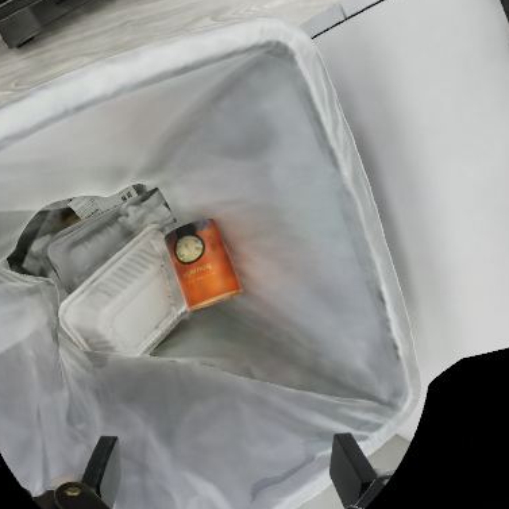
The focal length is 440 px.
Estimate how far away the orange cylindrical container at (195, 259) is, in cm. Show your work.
Actual size ≈ 7.4 cm
Edge pixels: (175, 273), (228, 253)
Size in the image = √((228 − 175)² + (273 − 253)²) = 57 px
Distance = focal length × actual size / size in the image = 440 × 7.4 / 57 = 57.1 cm
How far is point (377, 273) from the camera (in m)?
0.331
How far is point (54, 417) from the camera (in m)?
0.365
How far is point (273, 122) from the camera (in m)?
0.365
